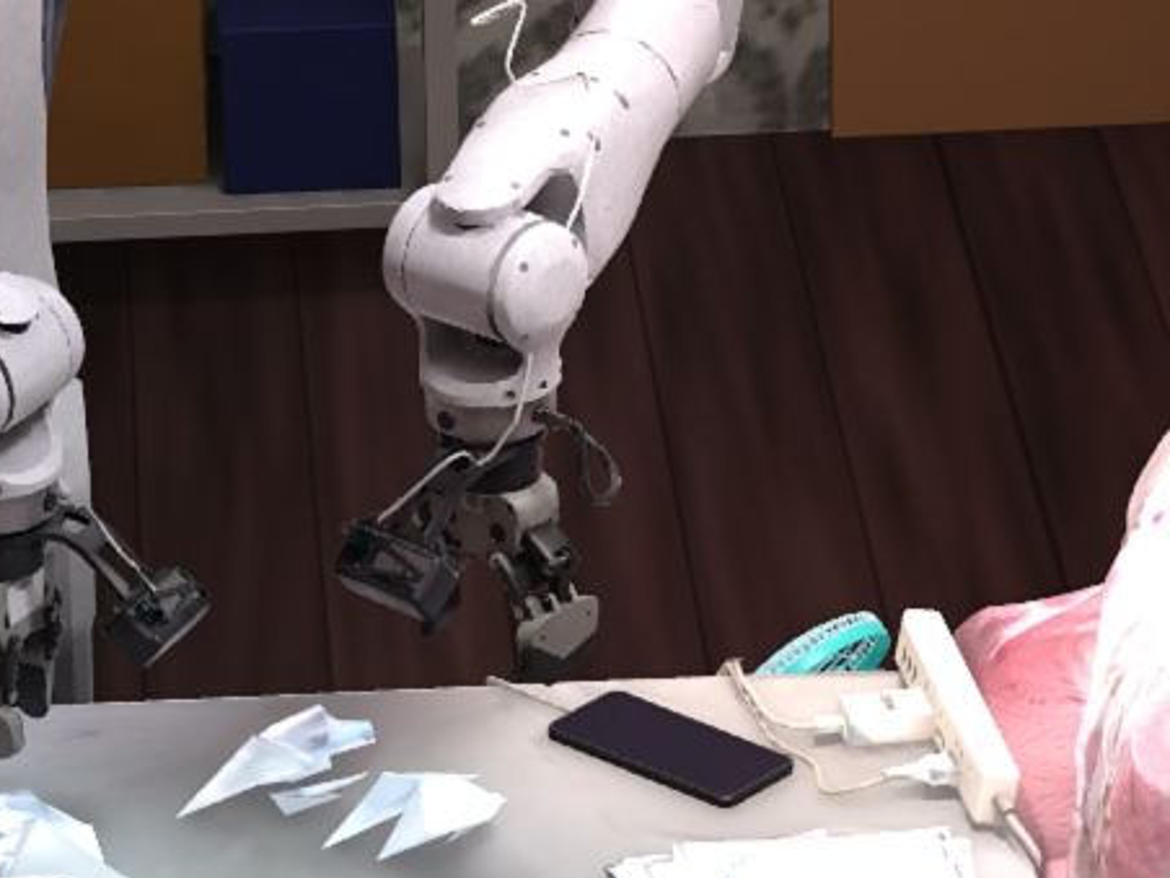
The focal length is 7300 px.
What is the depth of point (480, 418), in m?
4.191
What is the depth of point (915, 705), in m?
4.548
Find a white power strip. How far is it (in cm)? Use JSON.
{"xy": [995, 765], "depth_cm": 443.3}
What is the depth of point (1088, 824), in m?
4.193
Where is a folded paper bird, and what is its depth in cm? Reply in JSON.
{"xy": [265, 752], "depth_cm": 448.9}
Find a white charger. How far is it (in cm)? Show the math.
Location: (871, 716)
Edges: (844, 722), (931, 713)
Span in the image = sqrt((931 - 844)^2 + (722 - 713)^2) = 87 px
Physical span ≈ 5.5 cm
Depth = focal length * physical span / span in the image = 7300 * 5.5 / 87 = 461.5 cm
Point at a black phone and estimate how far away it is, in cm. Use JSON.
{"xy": [723, 767], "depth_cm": 451.3}
